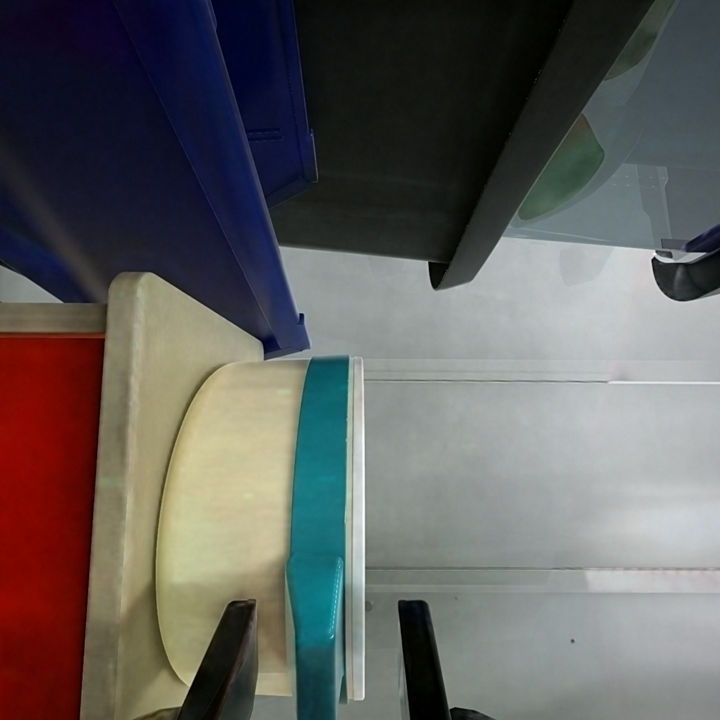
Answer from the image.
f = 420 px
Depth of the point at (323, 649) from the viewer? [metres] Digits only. 0.093
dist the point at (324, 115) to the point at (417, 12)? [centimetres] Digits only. 9.1
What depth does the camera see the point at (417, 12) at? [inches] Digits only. 8.5
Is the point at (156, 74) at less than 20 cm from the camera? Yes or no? yes
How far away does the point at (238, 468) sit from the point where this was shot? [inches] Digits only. 4.7
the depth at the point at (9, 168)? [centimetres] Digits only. 13.0
